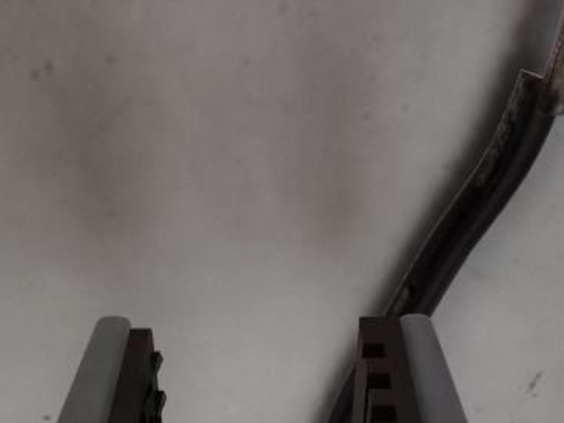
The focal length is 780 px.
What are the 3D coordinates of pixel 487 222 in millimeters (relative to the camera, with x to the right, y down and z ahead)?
(25, 1, 93)

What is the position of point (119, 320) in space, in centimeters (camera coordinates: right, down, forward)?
(-1.6, 1.1, 7.7)

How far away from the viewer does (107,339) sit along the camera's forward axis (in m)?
0.07

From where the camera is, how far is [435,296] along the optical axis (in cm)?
9.9

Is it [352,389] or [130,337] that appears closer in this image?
[130,337]

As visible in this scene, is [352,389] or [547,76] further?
[352,389]

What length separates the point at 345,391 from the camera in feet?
0.36

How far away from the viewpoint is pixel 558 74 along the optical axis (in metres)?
0.08

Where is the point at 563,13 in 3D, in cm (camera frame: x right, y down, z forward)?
(2.8, -2.0, 7.8)

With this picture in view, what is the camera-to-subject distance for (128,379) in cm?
7.1

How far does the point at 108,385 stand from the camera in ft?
0.23

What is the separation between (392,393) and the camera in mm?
69

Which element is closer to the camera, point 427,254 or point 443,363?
point 443,363

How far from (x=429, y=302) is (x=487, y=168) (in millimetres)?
20

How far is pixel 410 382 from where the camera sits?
2.75 inches

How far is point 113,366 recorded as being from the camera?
0.235 ft

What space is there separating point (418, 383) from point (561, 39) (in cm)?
3.8
